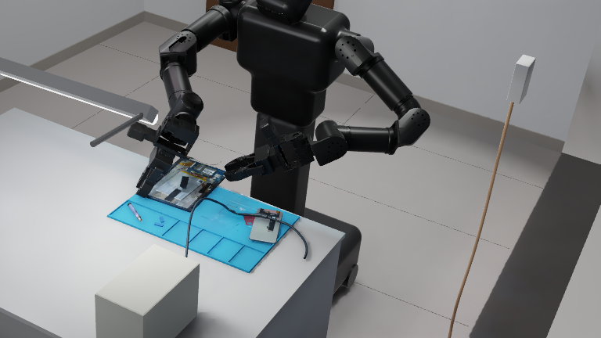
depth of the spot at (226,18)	2.76 m.
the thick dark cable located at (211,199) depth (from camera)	2.34 m.
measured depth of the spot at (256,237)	2.34 m.
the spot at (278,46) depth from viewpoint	2.71 m.
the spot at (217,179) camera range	2.57 m.
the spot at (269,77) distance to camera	2.79 m.
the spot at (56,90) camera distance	1.83 m.
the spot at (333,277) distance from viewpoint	2.48 m.
